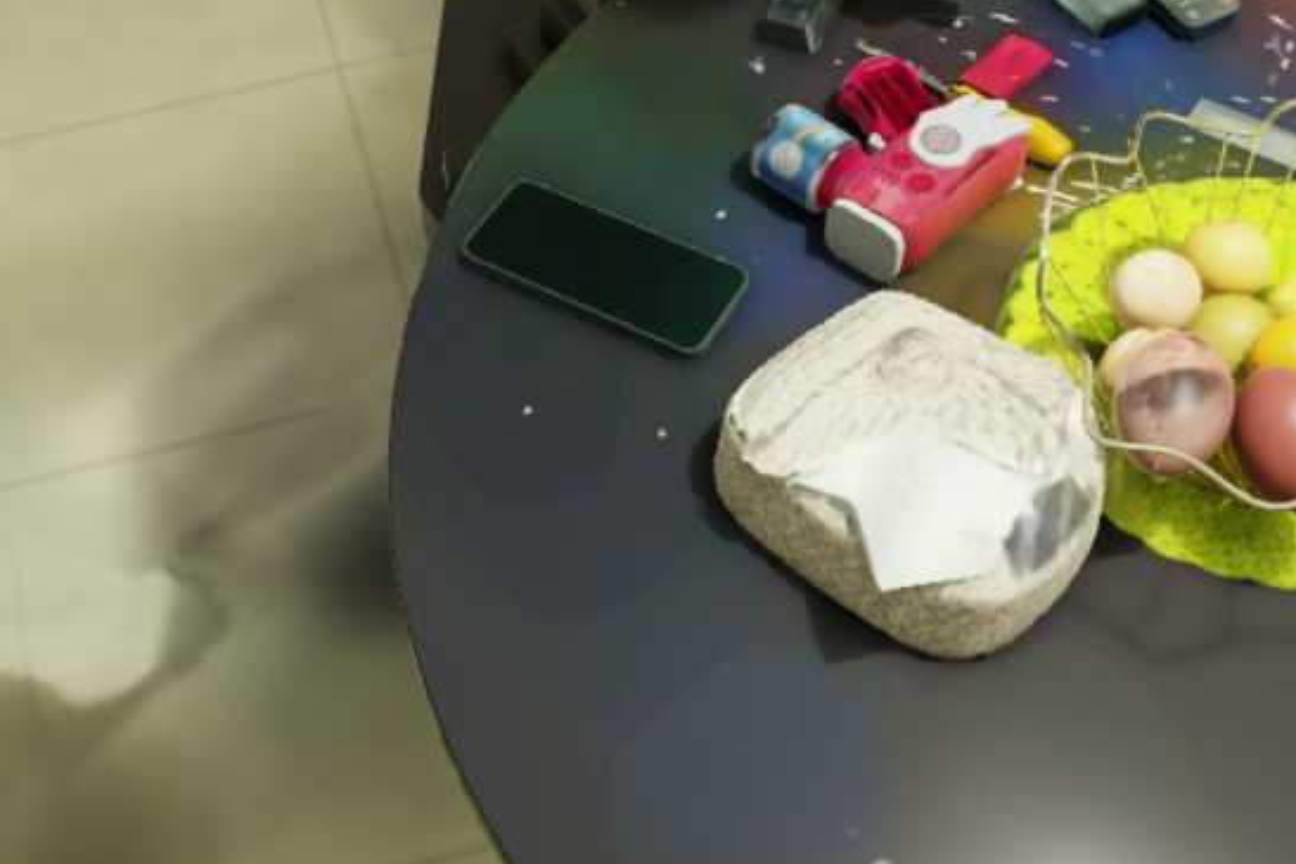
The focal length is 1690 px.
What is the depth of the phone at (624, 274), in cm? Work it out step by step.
Actual size ≈ 17.7 cm
Edges: (488, 215), (727, 320)
Size in pixels = √((727 - 488)² + (320 - 215)²) = 261 px
Distance = focal length · actual size / size in pixels = 1690 · 17.7 / 261 = 114.6 cm
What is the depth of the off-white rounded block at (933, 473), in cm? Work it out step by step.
Actual size ≈ 20.5 cm
Edges: (774, 357), (1075, 576)
Size in pixels = √((1075 - 774)² + (576 - 357)²) = 372 px
Distance = focal length · actual size / size in pixels = 1690 · 20.5 / 372 = 93.1 cm
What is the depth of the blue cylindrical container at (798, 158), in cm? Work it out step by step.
Actual size ≈ 5.3 cm
Edges: (779, 189), (824, 118)
Size in pixels = √((824 - 779)² + (189 - 118)²) = 84 px
Distance = focal length · actual size / size in pixels = 1690 · 5.3 / 84 = 106.6 cm
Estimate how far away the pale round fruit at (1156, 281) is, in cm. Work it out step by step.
Actual size ≈ 4.4 cm
Edges: (1156, 249), (1156, 326)
Size in pixels = 326 - 249 = 77 px
Distance = focal length · actual size / size in pixels = 1690 · 4.4 / 77 = 96.6 cm
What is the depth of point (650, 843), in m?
0.867
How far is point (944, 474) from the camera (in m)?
0.909
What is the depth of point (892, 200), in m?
1.041
